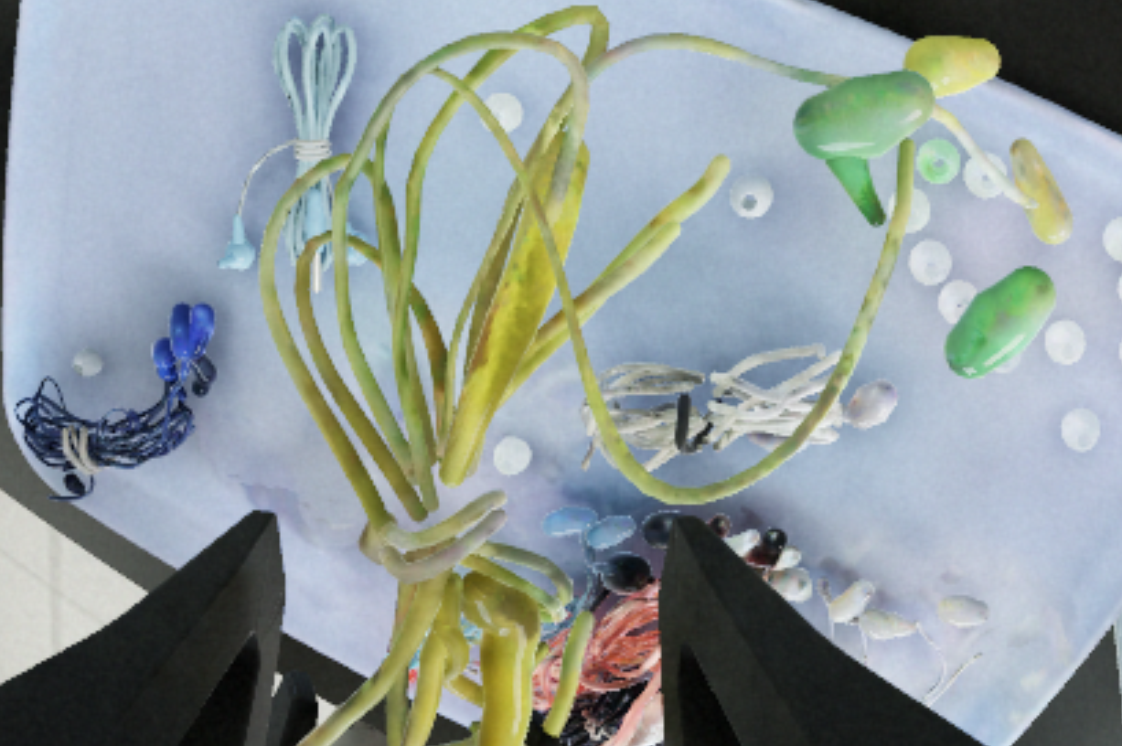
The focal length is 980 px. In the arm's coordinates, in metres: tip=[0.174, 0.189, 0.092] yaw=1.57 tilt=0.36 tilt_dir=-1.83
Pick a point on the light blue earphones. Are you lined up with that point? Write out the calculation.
Light blue earphones: pixel (314, 69)
Where the gripper would land: (695, 204)
Error right in the picture ≈ -0.105 m
Error up in the picture ≈ 0.025 m
Picture right, in the arm's axes = (cos(yaw), sin(yaw)) = (cos(1.57), sin(1.57)) = (0.001, 1.000)
Picture up, in the arm's axes = (-sin(yaw), cos(yaw)) = (-1.000, 0.001)
Move = error right × picture right + error up × picture up = -0.105 × (0.001, 1.000) + 0.025 × (-1.000, 0.001) = (-0.025, -0.105) m
New position = tip + move = (0.174, 0.189) + (-0.025, -0.105) = (0.149, 0.084) m
Distance to move = √((-0.025)² + (-0.105)²) = 0.108 m
Lined up (within 0.02 m)? 0.108 ≥ 0.02, so no
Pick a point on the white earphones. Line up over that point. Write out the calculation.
White earphones: pixel (676, 412)
Where the gripper would land: (695, 204)
Error right in the picture ≈ 0.005 m
Error up in the picture ≈ -0.046 m
Picture right, in the arm's axes = (cos(yaw), sin(yaw)) = (cos(1.57), sin(1.57)) = (0.001, 1.000)
Picture up, in the arm's axes = (-sin(yaw), cos(yaw)) = (-1.000, 0.001)
Move = error right × picture right + error up × picture up = 0.005 × (0.001, 1.000) + (-0.046) × (-1.000, 0.001) = (0.046, 0.005) m
New position = tip + move = (0.174, 0.189) + (0.046, 0.005) = (0.220, 0.194) m
Distance to move = √(0.046² + 0.005²) = 0.046 m
Lined up before the move (within 0.02 m)? 0.046 ≥ 0.02, so no
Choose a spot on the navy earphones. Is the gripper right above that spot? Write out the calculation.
Navy earphones: pixel (185, 330)
Where the gripper would land: (695, 204)
Error right in the picture ≈ -0.150 m
Error up in the picture ≈ -0.060 m
Picture right, in the arm's axes = (cos(yaw), sin(yaw)) = (cos(1.57), sin(1.57)) = (0.001, 1.000)
Picture up, in the arm's axes = (-sin(yaw), cos(yaw)) = (-1.000, 0.001)
Move = error right × picture right + error up × picture up = -0.150 × (0.001, 1.000) + (-0.060) × (-1.000, 0.001) = (0.060, -0.150) m
New position = tip + move = (0.174, 0.189) + (0.060, -0.150) = (0.234, 0.039) m
Distance to move = √(0.060² + (-0.150)²) = 0.162 m
Lined up (within 0.02 m)? 0.162 ≥ 0.02, so no
